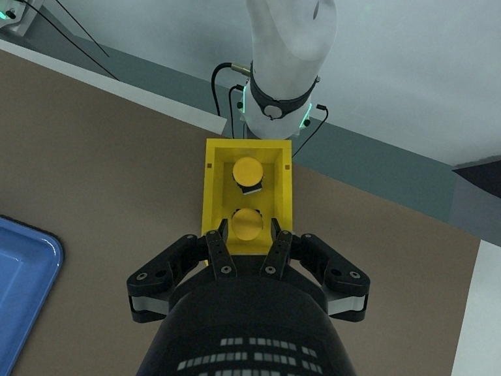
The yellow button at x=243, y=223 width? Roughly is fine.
4 centimeters, roughly.
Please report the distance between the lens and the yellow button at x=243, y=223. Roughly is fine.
Close to 20 centimeters.
